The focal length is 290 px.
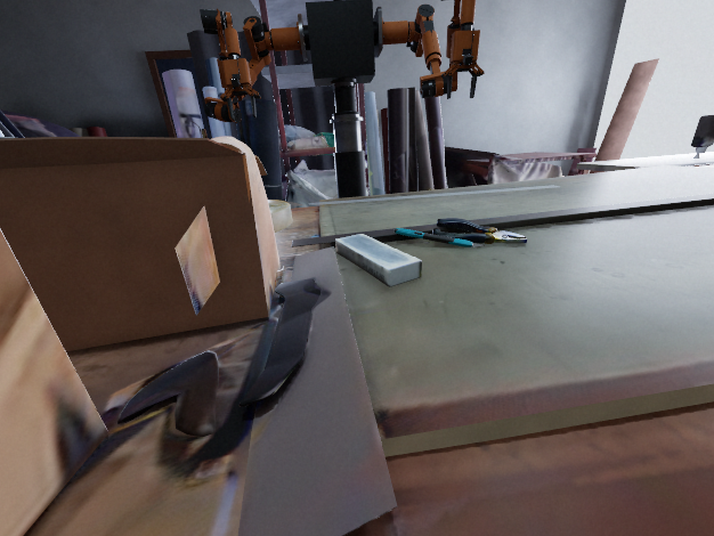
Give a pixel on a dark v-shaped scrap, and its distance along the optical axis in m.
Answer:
(194,394), 0.263 m

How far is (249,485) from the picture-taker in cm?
19.1

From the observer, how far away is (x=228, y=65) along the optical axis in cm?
103.0

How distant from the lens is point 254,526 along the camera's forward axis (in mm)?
168

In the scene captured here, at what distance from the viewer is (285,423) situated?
22.5 cm

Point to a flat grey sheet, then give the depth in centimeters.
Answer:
[301, 457], 19.5 centimeters

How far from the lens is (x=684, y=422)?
221mm

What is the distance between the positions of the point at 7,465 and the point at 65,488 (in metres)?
0.047

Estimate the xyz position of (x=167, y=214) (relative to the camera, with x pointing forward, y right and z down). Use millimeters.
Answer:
(320, -208, -58)

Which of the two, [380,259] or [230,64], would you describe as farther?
[230,64]

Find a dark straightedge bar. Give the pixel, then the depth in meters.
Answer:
(598, 210), 0.646 meters

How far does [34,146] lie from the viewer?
0.268m

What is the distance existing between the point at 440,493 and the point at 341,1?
1.604 metres

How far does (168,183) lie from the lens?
1.019 ft

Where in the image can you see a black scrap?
[300,318]

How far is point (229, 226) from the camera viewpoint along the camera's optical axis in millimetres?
336

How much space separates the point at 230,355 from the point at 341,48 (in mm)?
1406

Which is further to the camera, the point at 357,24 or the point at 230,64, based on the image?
the point at 357,24

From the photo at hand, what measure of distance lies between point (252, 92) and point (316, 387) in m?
1.136

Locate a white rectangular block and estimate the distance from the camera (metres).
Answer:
[382,256], 0.452 metres

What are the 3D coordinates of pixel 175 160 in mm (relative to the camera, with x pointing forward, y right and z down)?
(305, -190, -113)

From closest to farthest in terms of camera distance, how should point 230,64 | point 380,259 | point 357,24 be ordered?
point 380,259, point 230,64, point 357,24
